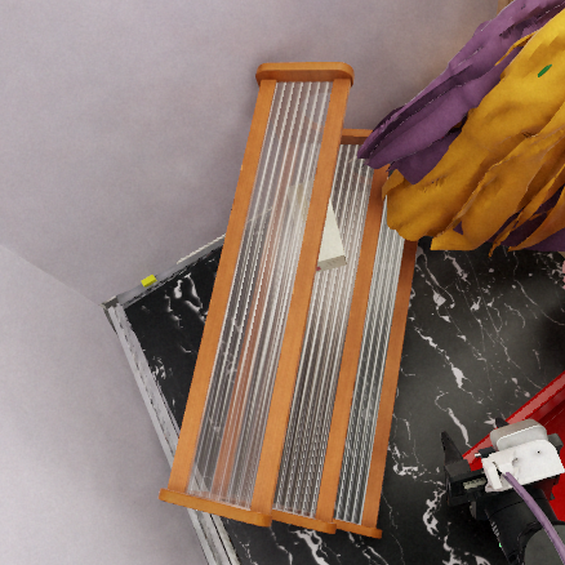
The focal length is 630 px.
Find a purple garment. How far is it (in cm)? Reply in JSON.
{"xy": [465, 74], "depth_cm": 56.6}
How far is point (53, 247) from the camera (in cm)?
87.1
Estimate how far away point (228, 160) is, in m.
0.868
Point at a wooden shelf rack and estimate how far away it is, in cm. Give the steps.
Pixel: (298, 453)
Edges: (268, 527), (326, 62)
Apparent size = sqrt((326 - 268)^2 + (527 - 62)^2) = 469 px
True size: about 49.7 cm
Depth = focal length * true size / apparent size = 630 * 49.7 / 469 = 66.8 cm
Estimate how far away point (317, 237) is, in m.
0.651
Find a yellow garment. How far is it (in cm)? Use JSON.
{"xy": [552, 115], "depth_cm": 54.3}
